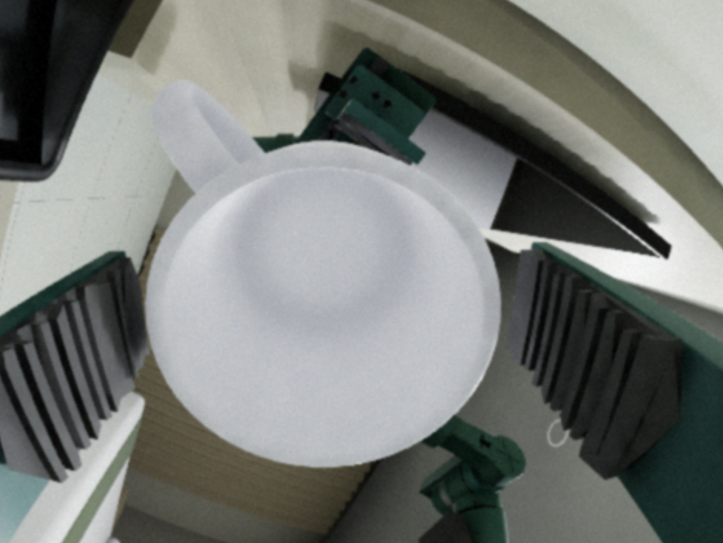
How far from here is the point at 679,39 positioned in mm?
279

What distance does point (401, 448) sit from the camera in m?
0.080

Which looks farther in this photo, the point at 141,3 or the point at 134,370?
the point at 141,3

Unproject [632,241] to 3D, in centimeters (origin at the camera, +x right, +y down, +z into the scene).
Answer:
(46.5, -4.3, 58.6)

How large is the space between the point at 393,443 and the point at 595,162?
1.872 ft

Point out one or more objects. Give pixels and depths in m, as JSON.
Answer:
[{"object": "white cup", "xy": [326, 267], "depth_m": 0.124}]

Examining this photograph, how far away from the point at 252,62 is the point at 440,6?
1.573 feet

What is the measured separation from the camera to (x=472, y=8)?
14.66 inches

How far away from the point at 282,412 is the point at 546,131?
536 millimetres

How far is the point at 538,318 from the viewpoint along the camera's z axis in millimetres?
72

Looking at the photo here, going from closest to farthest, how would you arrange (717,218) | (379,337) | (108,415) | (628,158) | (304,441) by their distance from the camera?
(108,415) → (304,441) → (379,337) → (628,158) → (717,218)

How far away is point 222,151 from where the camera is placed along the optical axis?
7.0cm

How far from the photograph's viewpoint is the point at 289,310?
0.410 ft

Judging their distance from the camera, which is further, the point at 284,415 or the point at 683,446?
the point at 284,415

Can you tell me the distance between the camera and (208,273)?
0.096 metres

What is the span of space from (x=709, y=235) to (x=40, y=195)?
1992 millimetres

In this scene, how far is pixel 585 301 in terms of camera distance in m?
0.057

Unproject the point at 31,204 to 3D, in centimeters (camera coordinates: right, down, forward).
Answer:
(-127.3, -24.5, 118.4)
